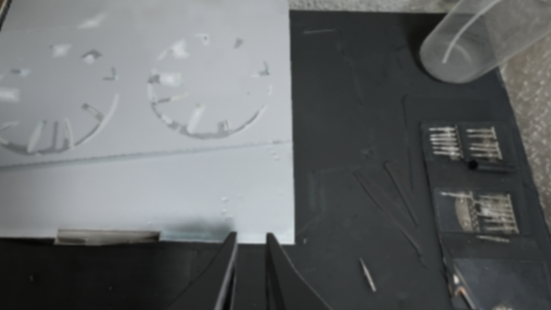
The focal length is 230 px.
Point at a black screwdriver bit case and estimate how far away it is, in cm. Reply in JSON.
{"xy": [513, 282], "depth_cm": 22.3}
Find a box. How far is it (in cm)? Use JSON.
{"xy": [189, 78], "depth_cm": 16.7}
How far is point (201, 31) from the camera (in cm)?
17.9
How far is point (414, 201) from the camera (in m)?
0.247
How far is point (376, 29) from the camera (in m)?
0.309
